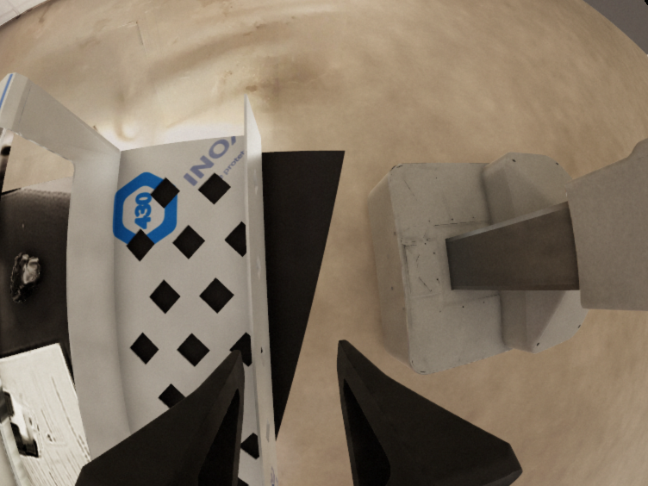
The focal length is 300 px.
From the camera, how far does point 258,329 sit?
11.8 centimetres

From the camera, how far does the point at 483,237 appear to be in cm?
54.0

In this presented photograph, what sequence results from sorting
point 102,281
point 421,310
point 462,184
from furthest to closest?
point 462,184
point 421,310
point 102,281

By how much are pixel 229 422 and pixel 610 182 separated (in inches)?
16.32

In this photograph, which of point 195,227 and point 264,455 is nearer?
point 264,455

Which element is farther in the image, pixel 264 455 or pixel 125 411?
pixel 125 411

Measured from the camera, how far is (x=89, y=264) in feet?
0.379

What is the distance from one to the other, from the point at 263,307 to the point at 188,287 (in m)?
0.044

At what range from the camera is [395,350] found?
0.725 m

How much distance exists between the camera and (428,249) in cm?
67.9

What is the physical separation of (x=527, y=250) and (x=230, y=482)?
0.504 m

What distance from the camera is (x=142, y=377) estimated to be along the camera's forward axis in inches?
5.26

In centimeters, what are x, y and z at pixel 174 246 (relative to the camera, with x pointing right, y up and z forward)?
(-7.8, -0.1, 14.7)

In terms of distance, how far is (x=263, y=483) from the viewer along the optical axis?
3.81 inches

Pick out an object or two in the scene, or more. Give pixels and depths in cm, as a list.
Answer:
- white perforated metal panel (113,400): 11.8 cm

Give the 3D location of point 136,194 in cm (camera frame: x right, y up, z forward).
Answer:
(-10.5, 2.9, 14.7)

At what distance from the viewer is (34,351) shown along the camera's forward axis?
4.87 inches

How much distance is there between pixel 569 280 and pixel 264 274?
42.3 cm
